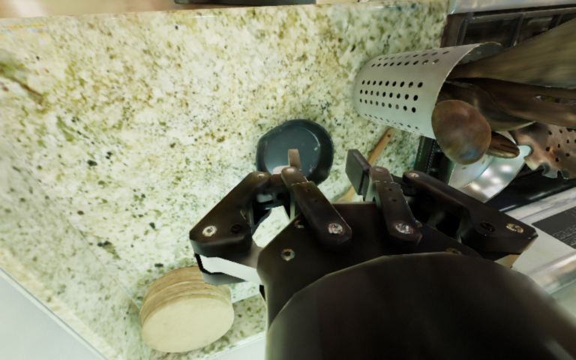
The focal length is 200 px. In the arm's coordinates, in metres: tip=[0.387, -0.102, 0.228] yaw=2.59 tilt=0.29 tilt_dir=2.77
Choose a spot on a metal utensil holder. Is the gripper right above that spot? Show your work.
Metal utensil holder: at (435, 78)
Spot straight below the gripper: (265, 114)
Gap right in the image ≈ 0.176 m
Gap up in the image ≈ 0.060 m
Image right, in the arm's axes = (cos(yaw), sin(yaw)) = (cos(2.59), sin(2.59)) = (-0.852, 0.524)
Image up, in the arm's axes = (-sin(yaw), cos(yaw)) = (-0.524, -0.852)
Move = gap right × image right + gap up × image up = 0.176 × (-0.852, 0.524) + 0.060 × (-0.524, -0.852) = (-0.181, 0.041) m
Target = tip + move = (0.387, -0.102) + (-0.181, 0.041) = (0.206, -0.061) m
Distance to move = √((-0.181)² + 0.041²) = 0.186 m
Lined up (within 0.02 m)? 0.186 ≥ 0.02, so no
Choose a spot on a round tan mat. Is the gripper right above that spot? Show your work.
Round tan mat: at (190, 291)
Spot straight below the gripper: (265, 114)
Gap right in the image ≈ -0.182 m
Gap up in the image ≈ -0.324 m
Image right, in the arm's axes = (cos(yaw), sin(yaw)) = (cos(2.59), sin(2.59)) = (-0.852, 0.524)
Image up, in the arm's axes = (-sin(yaw), cos(yaw)) = (-0.524, -0.852)
Move = gap right × image right + gap up × image up = -0.182 × (-0.852, 0.524) + (-0.324) × (-0.524, -0.852) = (0.325, 0.181) m
Target = tip + move = (0.387, -0.102) + (0.325, 0.181) = (0.712, 0.079) m
Distance to move = √(0.325² + 0.181²) = 0.372 m
Lined up (within 0.02 m)? 0.372 ≥ 0.02, so no
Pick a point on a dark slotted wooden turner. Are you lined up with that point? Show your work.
Dark slotted wooden turner: at (538, 110)
Spot straight below the gripper: (265, 114)
Gap right in the image ≈ 0.257 m
Gap up in the image ≈ 0.030 m
Image right, in the arm's axes = (cos(yaw), sin(yaw)) = (cos(2.59), sin(2.59)) = (-0.852, 0.524)
Image up, in the arm's axes = (-sin(yaw), cos(yaw)) = (-0.524, -0.852)
Move = gap right × image right + gap up × image up = 0.257 × (-0.852, 0.524) + 0.030 × (-0.524, -0.852) = (-0.235, 0.109) m
Target = tip + move = (0.387, -0.102) + (-0.235, 0.109) = (0.152, 0.007) m
Distance to move = √((-0.235)² + 0.109²) = 0.259 m
Lined up (within 0.02 m)? 0.259 ≥ 0.02, so no
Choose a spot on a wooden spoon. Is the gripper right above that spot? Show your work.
Wooden spoon: at (460, 147)
Spot straight below the gripper: (265, 114)
Gap right in the image ≈ 0.161 m
Gap up in the image ≈ -0.003 m
Image right, in the arm's axes = (cos(yaw), sin(yaw)) = (cos(2.59), sin(2.59)) = (-0.852, 0.524)
Image up, in the arm's axes = (-sin(yaw), cos(yaw)) = (-0.524, -0.852)
Move = gap right × image right + gap up × image up = 0.161 × (-0.852, 0.524) + (-0.003) × (-0.524, -0.852) = (-0.136, 0.087) m
Target = tip + move = (0.387, -0.102) + (-0.136, 0.087) = (0.251, -0.015) m
Distance to move = √((-0.136)² + 0.087²) = 0.161 m
Lined up (within 0.02 m)? 0.161 ≥ 0.02, so no
